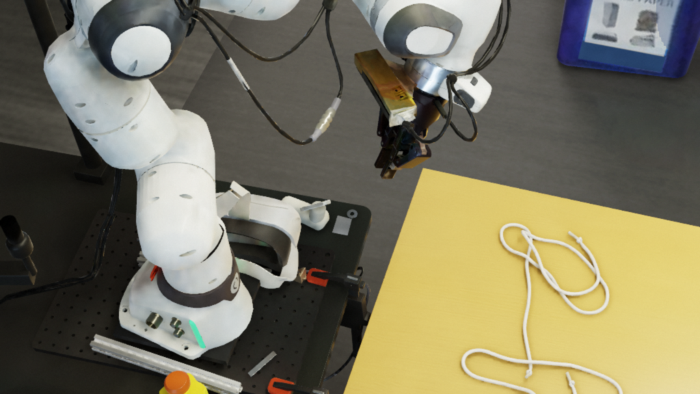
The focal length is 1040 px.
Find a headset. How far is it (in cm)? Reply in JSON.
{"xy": [250, 239], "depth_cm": 181.6}
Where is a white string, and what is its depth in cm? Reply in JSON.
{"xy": [543, 362], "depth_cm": 174.0}
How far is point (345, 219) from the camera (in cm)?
191.5
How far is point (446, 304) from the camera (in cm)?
183.6
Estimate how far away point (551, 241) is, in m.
1.905
